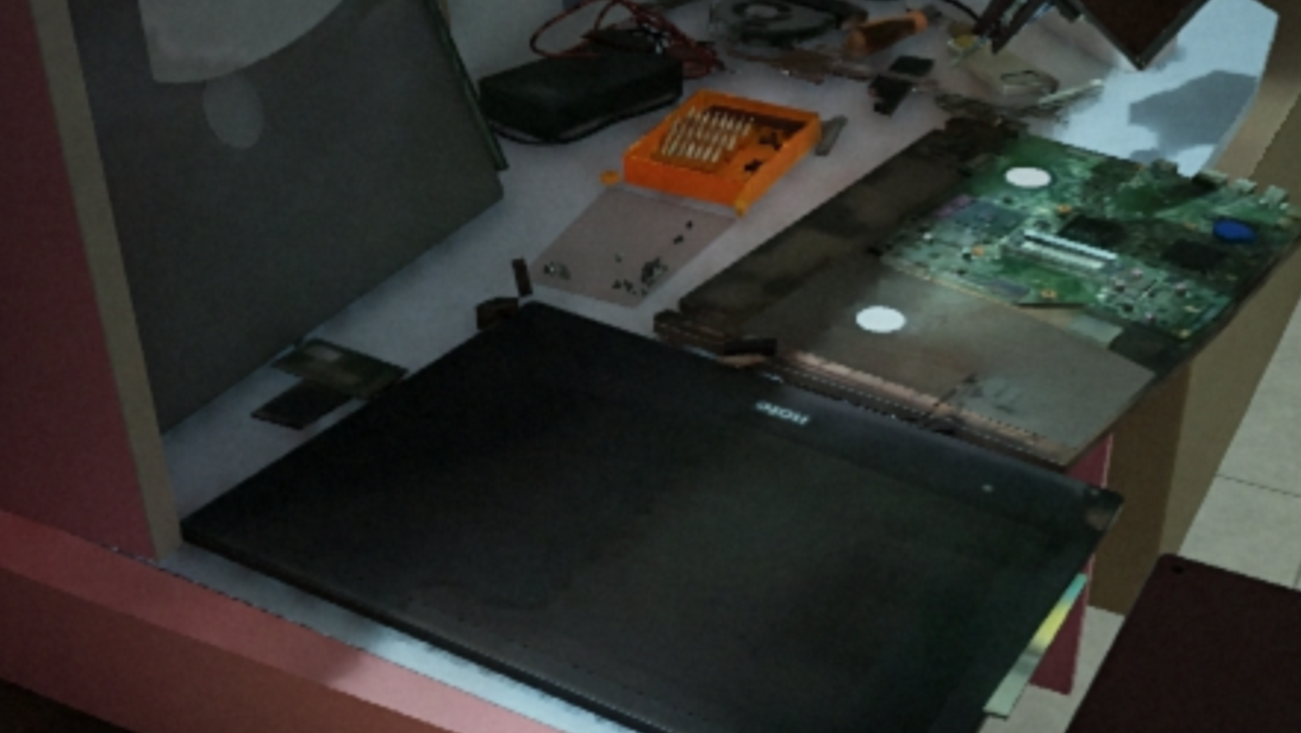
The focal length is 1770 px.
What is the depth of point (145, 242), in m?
0.87
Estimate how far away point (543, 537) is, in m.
0.81
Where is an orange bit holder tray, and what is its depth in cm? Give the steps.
Location: (640, 169)
Edge pixels: (642, 135), (790, 167)
Size in the image = √((790 - 642)² + (167 - 135)²) = 151 px
Real size ≈ 9.9 cm
Distance from the camera = focal length · real size / size in the image = 1770 · 9.9 / 151 = 116.0 cm
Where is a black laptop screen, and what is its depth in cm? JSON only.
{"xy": [790, 569], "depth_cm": 79.6}
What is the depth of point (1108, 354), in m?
0.97
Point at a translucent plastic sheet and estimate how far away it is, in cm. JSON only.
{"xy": [581, 239], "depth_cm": 106.9}
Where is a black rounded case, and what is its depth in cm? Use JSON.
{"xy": [610, 72], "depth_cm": 122.7}
